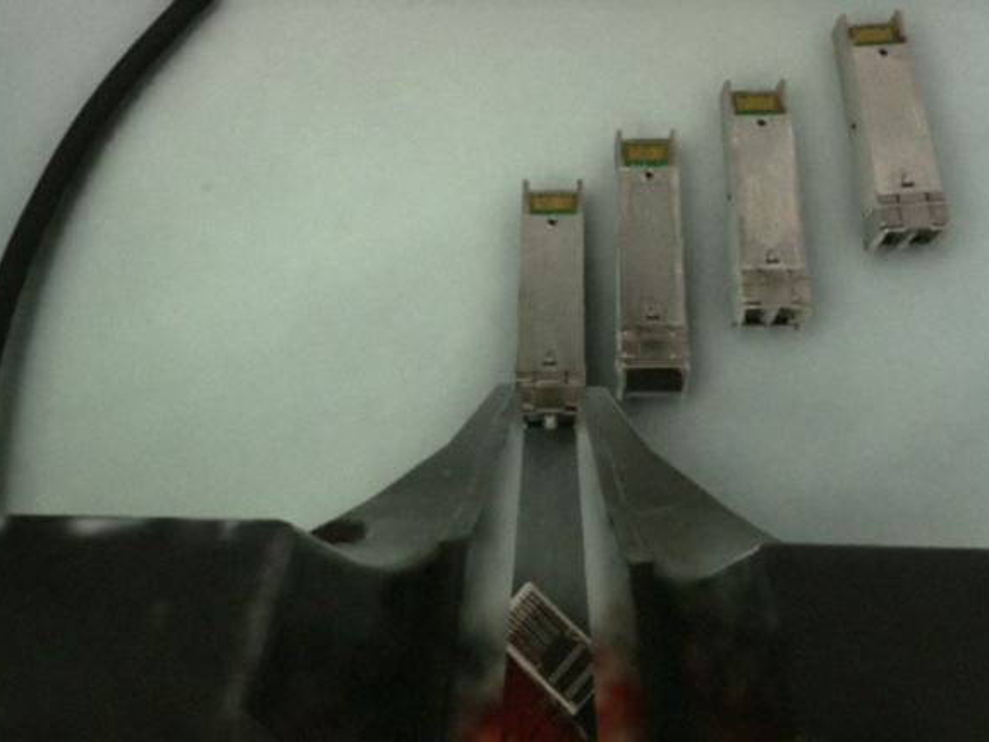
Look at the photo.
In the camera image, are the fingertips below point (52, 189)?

yes

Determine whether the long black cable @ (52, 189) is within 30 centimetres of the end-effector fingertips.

yes

